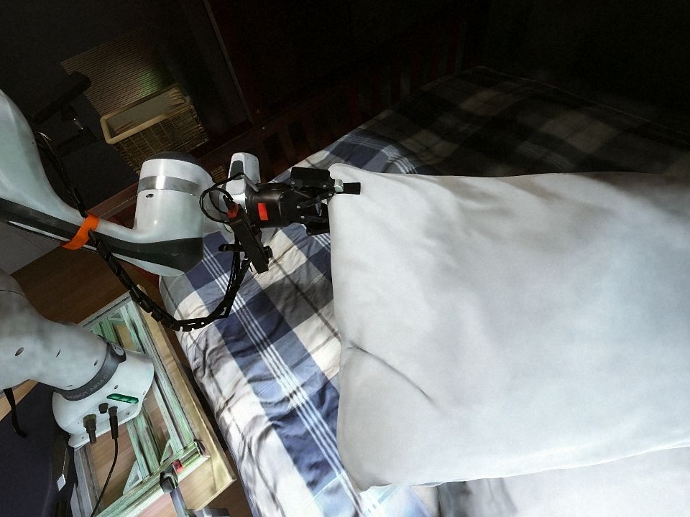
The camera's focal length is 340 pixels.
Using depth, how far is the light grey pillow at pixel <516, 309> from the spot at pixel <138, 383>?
Around 0.742 m.
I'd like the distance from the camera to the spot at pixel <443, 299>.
That's 0.442 m.
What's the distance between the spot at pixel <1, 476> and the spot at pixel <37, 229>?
Somewhere around 0.626 m.
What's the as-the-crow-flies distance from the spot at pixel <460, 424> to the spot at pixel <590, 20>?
About 1.435 m apart.
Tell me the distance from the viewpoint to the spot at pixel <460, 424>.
Roughly 0.384 m from the viewpoint.
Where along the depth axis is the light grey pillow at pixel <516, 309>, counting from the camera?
Roughly 0.433 m from the viewpoint.
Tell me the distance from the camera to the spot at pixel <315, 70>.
The camera is 2.062 m from the spot at pixel <315, 70>.
